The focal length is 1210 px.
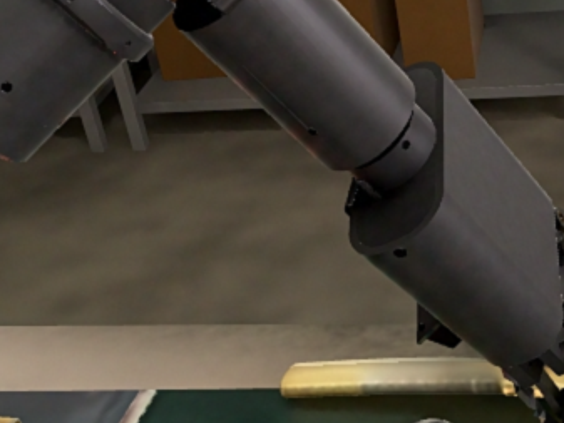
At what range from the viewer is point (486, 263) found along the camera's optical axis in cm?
45.9

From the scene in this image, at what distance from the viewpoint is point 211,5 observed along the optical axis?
41.6cm

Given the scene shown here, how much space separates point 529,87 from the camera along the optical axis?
2455 millimetres

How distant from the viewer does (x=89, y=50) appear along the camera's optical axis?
1.278ft

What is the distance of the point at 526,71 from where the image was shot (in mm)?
2517

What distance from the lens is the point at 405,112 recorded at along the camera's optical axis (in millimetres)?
447

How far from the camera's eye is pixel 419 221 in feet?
1.454

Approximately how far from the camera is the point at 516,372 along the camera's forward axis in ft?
1.656

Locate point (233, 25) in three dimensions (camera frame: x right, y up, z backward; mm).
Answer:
(-16, 61, -408)

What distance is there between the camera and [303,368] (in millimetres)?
682
